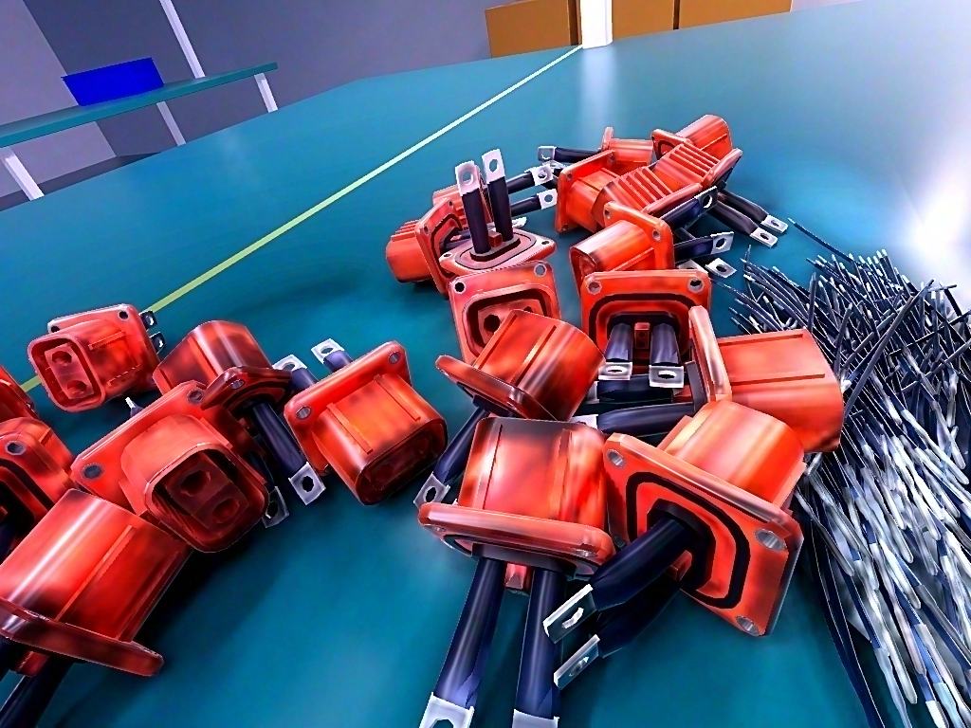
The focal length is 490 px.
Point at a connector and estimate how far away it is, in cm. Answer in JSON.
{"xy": [735, 466], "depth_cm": 9.5}
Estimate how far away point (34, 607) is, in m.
0.102
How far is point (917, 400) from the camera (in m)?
0.136
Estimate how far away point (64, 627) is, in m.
0.100
